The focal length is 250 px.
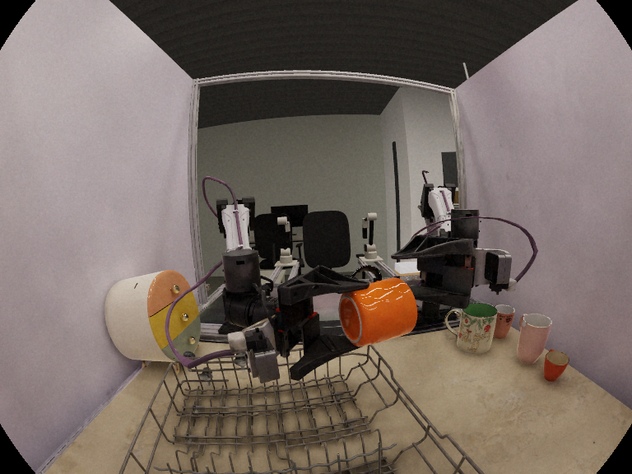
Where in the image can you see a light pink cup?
(538,331)

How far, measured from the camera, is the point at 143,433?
0.297 metres

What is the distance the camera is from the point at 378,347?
64.6 cm

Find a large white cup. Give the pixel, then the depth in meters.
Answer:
(469, 332), 0.538 meters

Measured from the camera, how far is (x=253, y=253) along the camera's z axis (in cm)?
35.9

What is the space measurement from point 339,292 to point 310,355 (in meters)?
0.102

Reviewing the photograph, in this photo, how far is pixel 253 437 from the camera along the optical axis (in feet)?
1.095

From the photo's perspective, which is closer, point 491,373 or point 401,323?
point 401,323

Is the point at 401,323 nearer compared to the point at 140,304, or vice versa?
the point at 401,323

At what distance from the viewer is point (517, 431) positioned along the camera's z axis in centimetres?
25.0

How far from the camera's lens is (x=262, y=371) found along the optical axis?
241 millimetres

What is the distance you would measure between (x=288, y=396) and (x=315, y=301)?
0.586 metres

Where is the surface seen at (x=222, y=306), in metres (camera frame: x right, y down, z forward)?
(-0.399, 0.297, 1.004)

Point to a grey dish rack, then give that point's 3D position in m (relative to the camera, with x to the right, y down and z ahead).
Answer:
[208, 378], at (-0.237, 0.313, 0.463)

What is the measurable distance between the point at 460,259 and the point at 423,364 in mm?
336

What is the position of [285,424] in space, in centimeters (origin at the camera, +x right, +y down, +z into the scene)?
(-5.8, 35.1, 38.2)

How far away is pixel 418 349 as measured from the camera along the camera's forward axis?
60.9 centimetres

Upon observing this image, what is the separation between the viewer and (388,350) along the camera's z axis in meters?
0.627

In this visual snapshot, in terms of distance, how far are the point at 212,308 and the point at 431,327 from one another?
853 mm

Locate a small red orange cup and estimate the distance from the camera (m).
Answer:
[550,367], 0.326 m

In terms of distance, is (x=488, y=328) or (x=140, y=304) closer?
(x=140, y=304)
